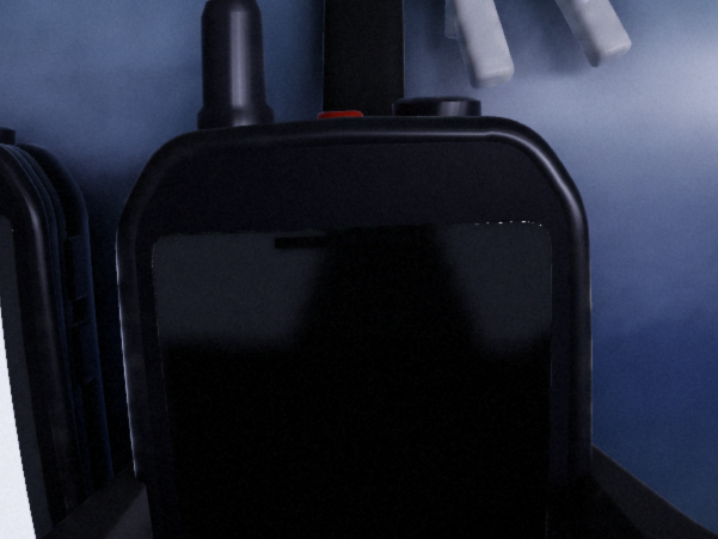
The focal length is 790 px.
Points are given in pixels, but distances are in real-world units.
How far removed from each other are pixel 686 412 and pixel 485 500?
7.1 cm

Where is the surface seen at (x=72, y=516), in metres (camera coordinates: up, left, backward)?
(-0.029, 0.032, -0.084)

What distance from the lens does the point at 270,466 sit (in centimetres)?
9.3

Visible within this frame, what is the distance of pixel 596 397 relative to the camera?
14.4cm

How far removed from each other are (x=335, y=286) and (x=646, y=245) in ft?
0.250

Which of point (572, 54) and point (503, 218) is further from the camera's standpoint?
point (572, 54)

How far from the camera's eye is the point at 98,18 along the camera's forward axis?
0.439 ft

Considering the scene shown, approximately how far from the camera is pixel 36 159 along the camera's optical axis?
12.5cm

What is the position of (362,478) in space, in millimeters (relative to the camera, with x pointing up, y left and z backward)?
(-25, 0, -93)

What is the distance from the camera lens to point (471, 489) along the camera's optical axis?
0.093m

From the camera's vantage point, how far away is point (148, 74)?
0.135 m

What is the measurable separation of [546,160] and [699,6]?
0.244ft

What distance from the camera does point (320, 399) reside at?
91mm

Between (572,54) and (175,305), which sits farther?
(572,54)

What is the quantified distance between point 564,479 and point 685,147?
0.244 ft

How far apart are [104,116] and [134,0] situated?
2.2 cm

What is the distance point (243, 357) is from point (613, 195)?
0.080m

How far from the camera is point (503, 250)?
8.7cm

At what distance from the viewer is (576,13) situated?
0.394ft

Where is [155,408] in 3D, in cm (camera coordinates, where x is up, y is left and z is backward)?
(-1.7, 2.4, -9.2)
